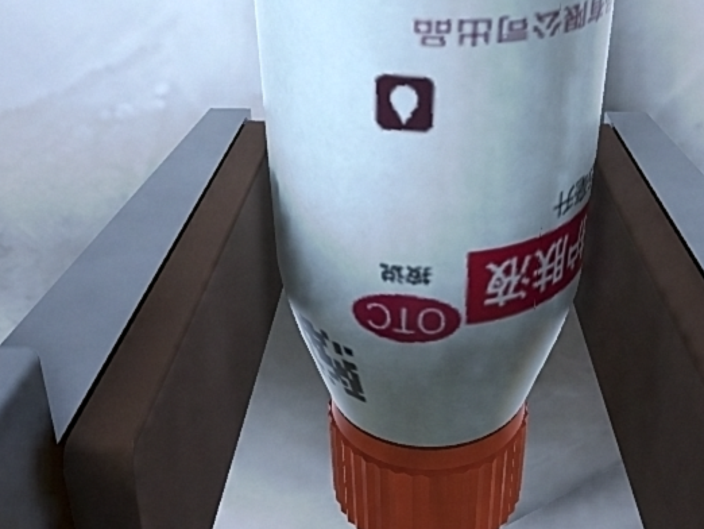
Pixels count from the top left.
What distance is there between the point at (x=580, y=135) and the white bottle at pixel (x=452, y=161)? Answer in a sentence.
My estimate is 1.1 centimetres.
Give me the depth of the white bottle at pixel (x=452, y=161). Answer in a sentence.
The depth is 6.0 centimetres.
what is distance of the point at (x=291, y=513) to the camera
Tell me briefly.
About 15.6 centimetres.
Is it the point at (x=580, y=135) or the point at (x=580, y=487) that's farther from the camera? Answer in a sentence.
The point at (x=580, y=487) is deeper.
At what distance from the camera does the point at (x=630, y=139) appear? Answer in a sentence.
It's 7.2 centimetres away.
